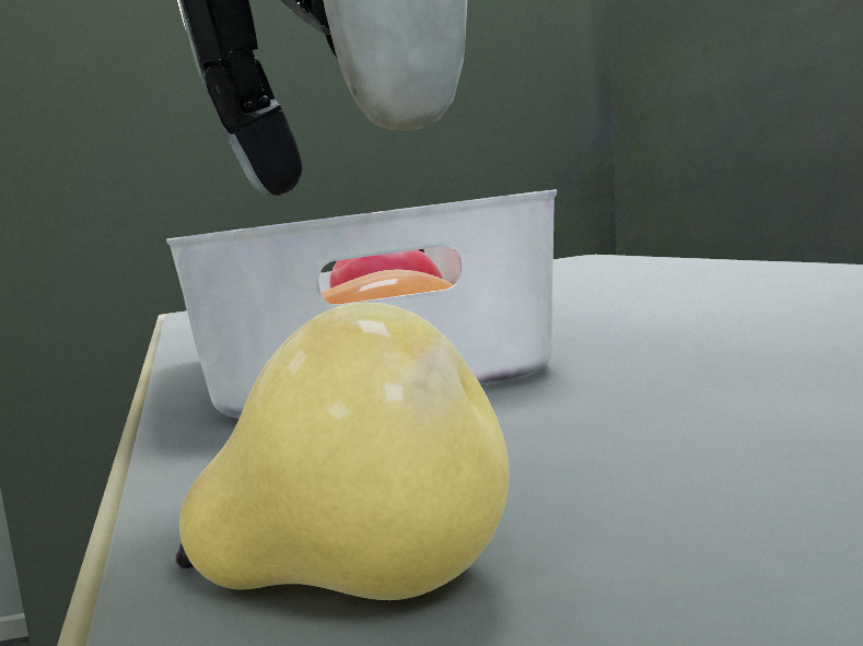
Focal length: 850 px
Operator: Can I get the width of the yellow pear?
Robot: Around 0.062 meters across.
Operator: What depth does the camera see the yellow pear at?
Robot: Maybe 0.174 meters.
